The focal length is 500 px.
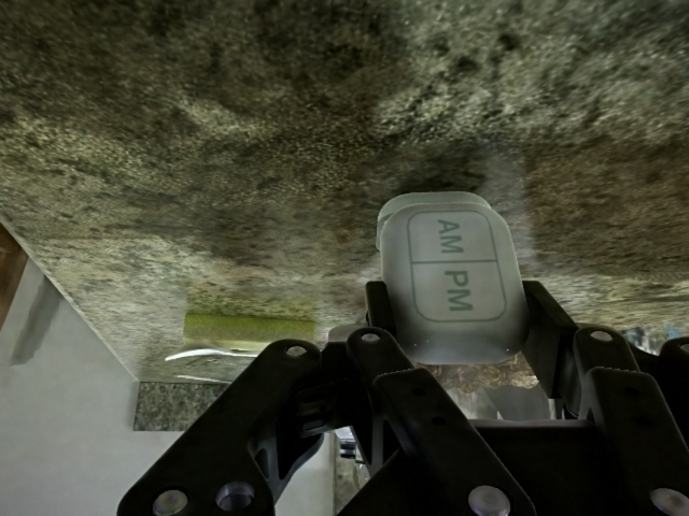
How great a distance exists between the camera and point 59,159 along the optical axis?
182mm

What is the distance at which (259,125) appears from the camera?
0.160 meters

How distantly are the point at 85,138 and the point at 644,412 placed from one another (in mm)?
176

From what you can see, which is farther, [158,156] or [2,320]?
[2,320]

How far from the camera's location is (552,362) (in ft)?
0.446

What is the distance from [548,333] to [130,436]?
1.135m

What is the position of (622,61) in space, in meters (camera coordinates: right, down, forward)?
(0.073, -0.052, 0.130)

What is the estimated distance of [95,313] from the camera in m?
0.433

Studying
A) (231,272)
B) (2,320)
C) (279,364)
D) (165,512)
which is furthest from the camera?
(2,320)

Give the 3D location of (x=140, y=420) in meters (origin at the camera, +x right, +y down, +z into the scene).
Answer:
(-0.441, 0.353, 1.075)

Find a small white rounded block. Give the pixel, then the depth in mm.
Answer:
(449, 264), 157 mm

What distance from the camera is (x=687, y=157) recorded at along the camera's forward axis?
175 millimetres

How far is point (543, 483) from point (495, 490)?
0.052 ft

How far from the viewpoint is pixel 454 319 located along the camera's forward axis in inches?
5.77

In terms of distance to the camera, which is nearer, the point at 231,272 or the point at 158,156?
the point at 158,156

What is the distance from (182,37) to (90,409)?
1.140 metres

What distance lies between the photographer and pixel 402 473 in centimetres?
8.4

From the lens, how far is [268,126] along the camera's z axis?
16.0 cm
